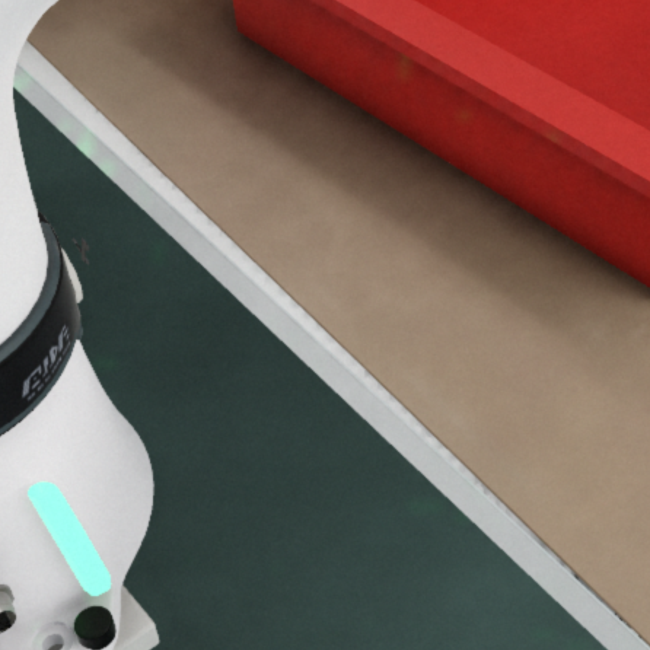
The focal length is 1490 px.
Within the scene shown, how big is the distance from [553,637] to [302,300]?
81.6 centimetres

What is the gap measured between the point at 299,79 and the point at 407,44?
0.361 feet

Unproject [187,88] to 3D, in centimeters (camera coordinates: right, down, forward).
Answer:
(-6.4, -11.0, 69.4)

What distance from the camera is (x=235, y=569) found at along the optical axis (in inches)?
55.50

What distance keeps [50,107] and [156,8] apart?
0.246ft

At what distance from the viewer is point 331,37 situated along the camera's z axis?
0.659 metres

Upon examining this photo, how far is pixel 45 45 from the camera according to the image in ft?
2.377

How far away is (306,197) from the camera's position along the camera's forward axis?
63.7 centimetres

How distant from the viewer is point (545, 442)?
21.24 inches

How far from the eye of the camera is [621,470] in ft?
1.733

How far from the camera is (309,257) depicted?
61.3 cm

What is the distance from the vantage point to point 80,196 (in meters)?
1.775

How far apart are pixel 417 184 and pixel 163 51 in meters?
0.156

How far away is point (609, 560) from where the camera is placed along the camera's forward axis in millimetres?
504

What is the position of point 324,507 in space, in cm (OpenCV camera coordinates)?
(0.0, 17.4, 144.6)

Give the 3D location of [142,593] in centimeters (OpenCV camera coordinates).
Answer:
(-16.5, 24.3, 140.1)
